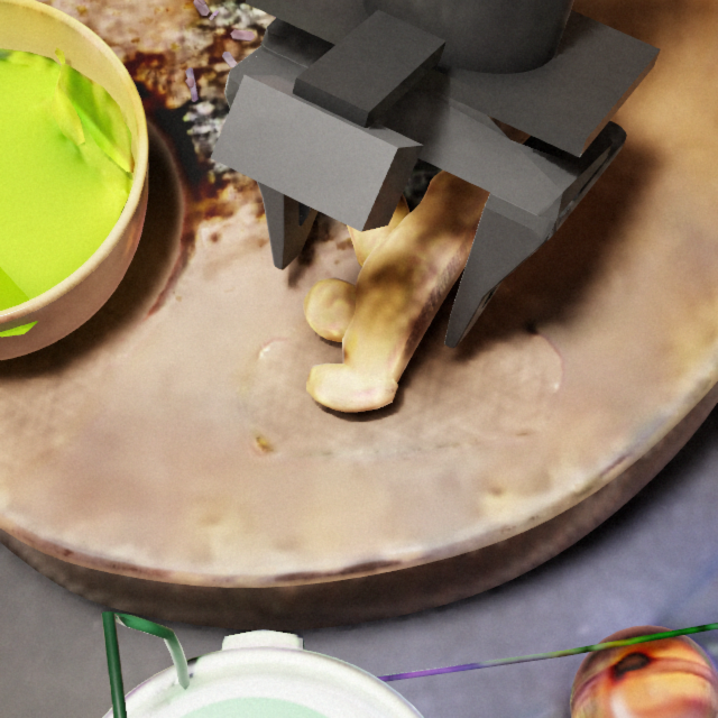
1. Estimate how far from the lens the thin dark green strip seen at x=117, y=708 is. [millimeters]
approx. 521 millimeters
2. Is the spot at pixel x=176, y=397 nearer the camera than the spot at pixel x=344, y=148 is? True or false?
false
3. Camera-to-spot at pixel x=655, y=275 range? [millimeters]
approx. 615 millimeters
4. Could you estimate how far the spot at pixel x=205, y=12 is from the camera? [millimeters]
approx. 652 millimeters
